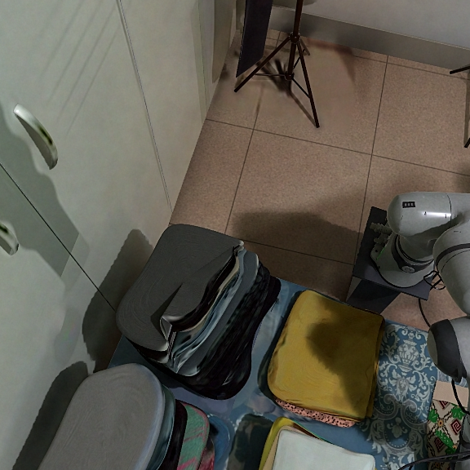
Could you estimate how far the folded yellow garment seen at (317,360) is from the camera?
1.42 meters.
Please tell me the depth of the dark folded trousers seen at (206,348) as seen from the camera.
1.23 meters.
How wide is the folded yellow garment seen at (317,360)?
0.28 meters.
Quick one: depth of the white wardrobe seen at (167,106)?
1.60 meters.
